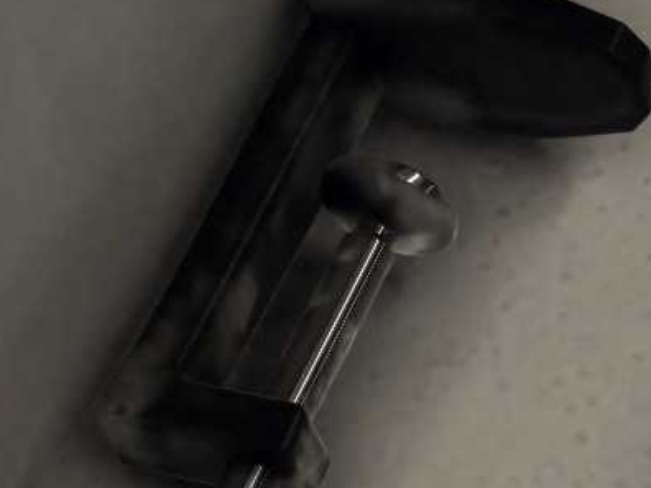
[INFO] point x=91, y=188 distance from lens: 384 mm
[INFO] point x=410, y=201 depth: 403 mm
[INFO] depth at point x=137, y=33: 382 mm
[INFO] nearer of point x=0, y=237 and point x=559, y=138: point x=0, y=237
